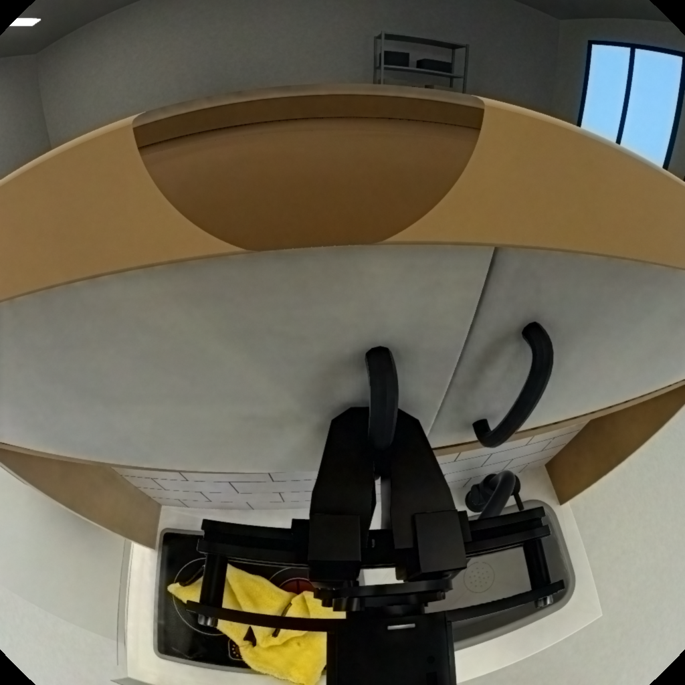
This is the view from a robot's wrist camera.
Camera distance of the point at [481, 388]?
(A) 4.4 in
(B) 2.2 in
A
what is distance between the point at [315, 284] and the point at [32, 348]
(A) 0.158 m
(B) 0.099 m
B
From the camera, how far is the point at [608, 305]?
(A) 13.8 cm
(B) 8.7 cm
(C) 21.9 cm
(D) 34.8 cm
B
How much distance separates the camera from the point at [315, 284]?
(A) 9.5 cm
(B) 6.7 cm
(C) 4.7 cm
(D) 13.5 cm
B
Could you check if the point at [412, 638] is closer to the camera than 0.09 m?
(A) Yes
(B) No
A
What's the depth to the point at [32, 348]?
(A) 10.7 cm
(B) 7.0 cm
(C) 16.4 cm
B
